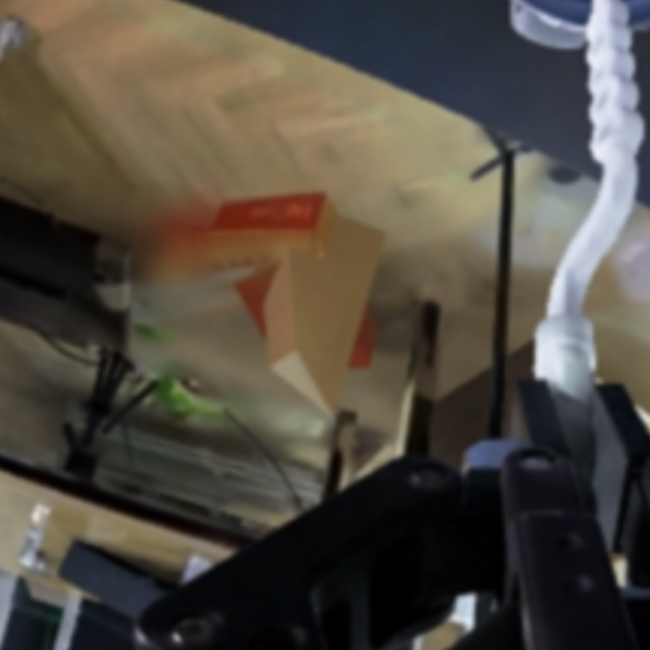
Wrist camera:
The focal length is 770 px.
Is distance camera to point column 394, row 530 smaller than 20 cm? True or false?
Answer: True.
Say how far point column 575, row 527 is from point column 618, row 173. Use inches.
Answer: 3.8 in.
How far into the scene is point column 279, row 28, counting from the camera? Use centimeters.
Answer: 53.8 cm.
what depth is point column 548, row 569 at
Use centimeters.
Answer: 8.6 cm.
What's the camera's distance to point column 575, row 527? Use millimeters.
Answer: 95 mm.
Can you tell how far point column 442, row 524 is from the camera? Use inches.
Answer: 4.5 in.
